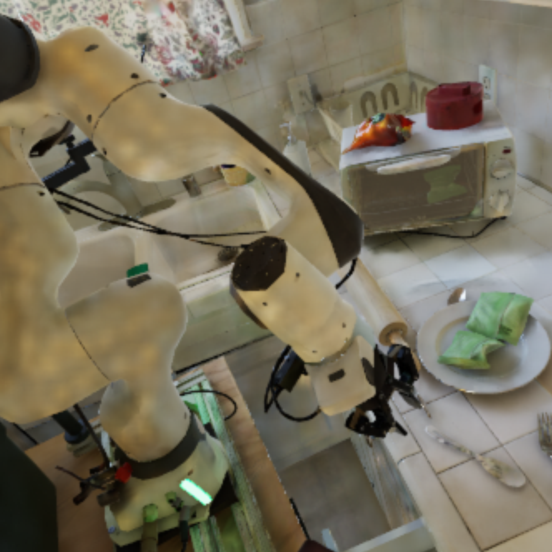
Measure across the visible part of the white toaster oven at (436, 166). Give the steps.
Actual size ≈ 36.2 cm
Edges: (339, 178), (516, 157)
Size in pixels = √((516 − 339)² + (178 − 157)²) = 178 px
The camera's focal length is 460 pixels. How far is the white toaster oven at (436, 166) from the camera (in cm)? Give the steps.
Depth = focal length × actual size / size in pixels = 460 × 36.2 / 178 = 93.6 cm
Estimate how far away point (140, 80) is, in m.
0.51
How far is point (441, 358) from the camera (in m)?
0.76
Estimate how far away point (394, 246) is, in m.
1.06
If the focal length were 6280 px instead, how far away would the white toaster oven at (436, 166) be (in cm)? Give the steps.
Depth = focal length × actual size / size in pixels = 6280 × 36.2 / 178 = 1277.2 cm
